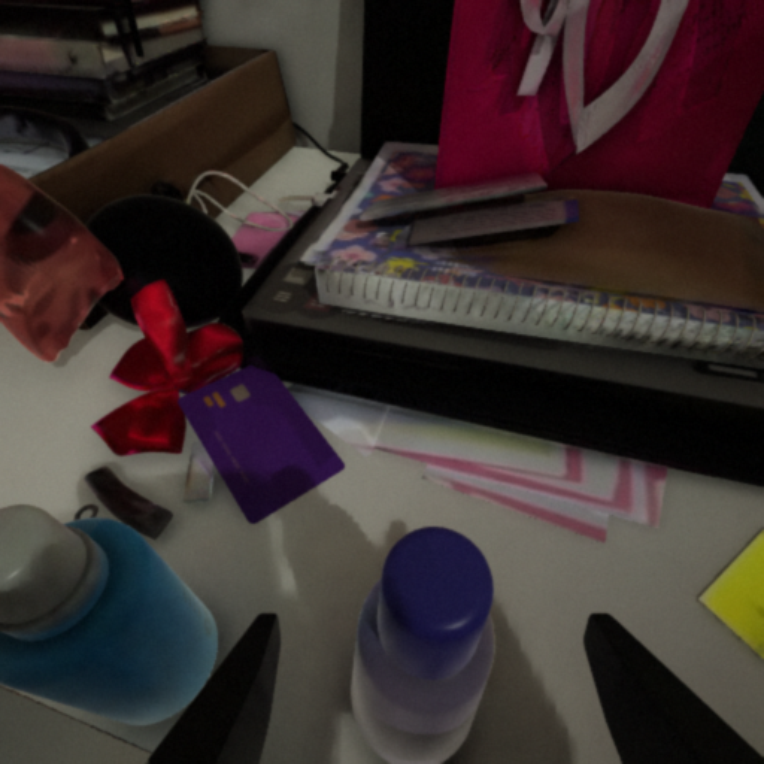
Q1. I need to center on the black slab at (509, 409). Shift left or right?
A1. right

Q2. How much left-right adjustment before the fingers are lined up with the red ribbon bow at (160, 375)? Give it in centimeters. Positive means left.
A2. +13.9

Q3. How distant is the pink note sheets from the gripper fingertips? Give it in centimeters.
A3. 12.9

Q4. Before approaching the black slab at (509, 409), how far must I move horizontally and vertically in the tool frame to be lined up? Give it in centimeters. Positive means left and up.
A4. (-5.6, -1.6)

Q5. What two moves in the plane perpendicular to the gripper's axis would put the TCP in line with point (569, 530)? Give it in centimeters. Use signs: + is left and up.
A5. (-7.3, -5.0)

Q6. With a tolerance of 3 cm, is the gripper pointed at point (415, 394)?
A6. Yep

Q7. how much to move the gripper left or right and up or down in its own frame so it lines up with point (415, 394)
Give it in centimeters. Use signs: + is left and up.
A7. (-0.6, -1.1)

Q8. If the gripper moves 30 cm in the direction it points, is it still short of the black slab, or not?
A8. Nope

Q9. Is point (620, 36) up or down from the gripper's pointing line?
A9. up

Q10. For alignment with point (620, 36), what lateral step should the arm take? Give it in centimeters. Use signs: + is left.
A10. -12.5

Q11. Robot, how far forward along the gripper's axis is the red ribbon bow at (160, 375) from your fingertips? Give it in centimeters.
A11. 16.8

